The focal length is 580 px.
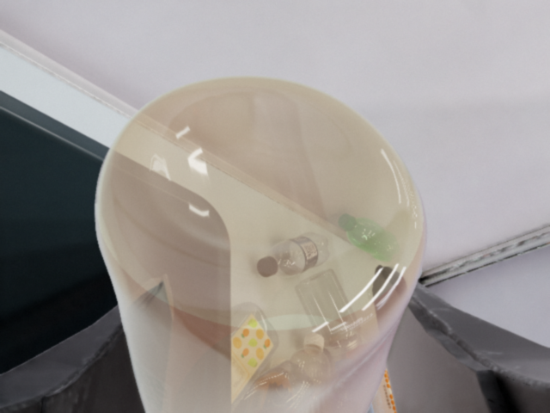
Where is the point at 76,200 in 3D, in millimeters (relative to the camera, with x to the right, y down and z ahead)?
(-114, -4, 334)

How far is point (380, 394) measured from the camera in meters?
0.94

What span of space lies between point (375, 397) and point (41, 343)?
63.5 cm

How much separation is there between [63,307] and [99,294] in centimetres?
4.0

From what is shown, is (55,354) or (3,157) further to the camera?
(3,157)

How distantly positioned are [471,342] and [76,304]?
37.6 centimetres

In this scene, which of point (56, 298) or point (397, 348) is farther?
point (56, 298)

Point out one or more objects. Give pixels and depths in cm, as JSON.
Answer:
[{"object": "clear plastic bottle", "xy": [297, 297], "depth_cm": 8.5}]

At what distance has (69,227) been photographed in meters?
0.35

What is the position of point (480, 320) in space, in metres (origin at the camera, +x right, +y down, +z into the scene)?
(0.036, 0.020, 0.103)

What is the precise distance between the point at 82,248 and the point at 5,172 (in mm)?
81

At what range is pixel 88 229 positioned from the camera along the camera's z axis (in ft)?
1.17

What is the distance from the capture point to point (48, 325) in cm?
43.8

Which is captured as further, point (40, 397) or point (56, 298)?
point (56, 298)

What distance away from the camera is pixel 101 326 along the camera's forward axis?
0.360 ft

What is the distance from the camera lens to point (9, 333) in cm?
46.1

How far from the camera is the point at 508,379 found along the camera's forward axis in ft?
0.24

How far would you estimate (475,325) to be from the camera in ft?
0.33
